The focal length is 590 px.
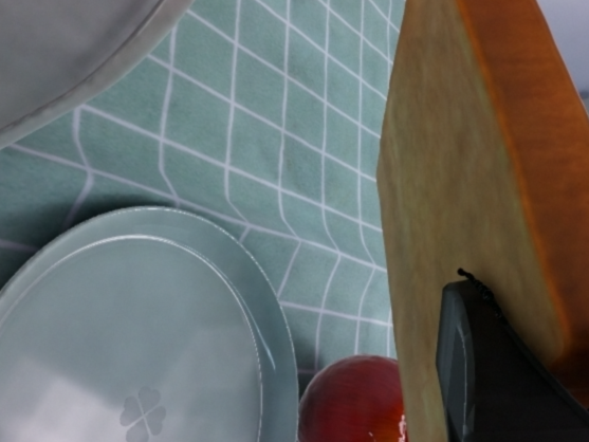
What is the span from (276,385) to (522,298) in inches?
9.79

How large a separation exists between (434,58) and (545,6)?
823 millimetres

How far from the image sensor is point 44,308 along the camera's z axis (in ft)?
0.744

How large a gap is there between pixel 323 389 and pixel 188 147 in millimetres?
150

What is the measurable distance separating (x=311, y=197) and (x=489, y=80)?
11.44 inches

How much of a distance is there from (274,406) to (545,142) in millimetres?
256

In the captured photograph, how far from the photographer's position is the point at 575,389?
8.9 centimetres

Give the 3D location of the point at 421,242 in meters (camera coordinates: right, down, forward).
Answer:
(0.033, 0.006, 0.153)

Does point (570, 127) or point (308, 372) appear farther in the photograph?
point (308, 372)

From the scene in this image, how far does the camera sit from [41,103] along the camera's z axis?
3.56 inches

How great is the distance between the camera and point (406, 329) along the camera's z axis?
172mm

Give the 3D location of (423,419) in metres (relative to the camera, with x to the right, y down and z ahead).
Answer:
(0.034, 0.052, 0.157)

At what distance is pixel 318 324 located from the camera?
1.256 feet

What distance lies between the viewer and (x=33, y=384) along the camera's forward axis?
0.722 feet

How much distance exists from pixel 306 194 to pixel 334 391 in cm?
12.9

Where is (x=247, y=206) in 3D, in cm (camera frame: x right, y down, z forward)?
(-2.6, -0.8, 33.6)

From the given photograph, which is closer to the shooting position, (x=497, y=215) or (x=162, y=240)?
(x=497, y=215)

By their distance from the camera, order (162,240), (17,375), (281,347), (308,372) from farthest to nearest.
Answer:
1. (308,372)
2. (281,347)
3. (162,240)
4. (17,375)

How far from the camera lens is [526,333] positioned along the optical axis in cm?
8.9

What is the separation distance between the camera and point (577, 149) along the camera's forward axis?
0.095m

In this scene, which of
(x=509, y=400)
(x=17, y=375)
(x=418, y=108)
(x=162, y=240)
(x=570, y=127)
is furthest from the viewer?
(x=162, y=240)

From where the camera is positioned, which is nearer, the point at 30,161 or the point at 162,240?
the point at 30,161

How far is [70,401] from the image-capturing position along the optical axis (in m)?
0.231
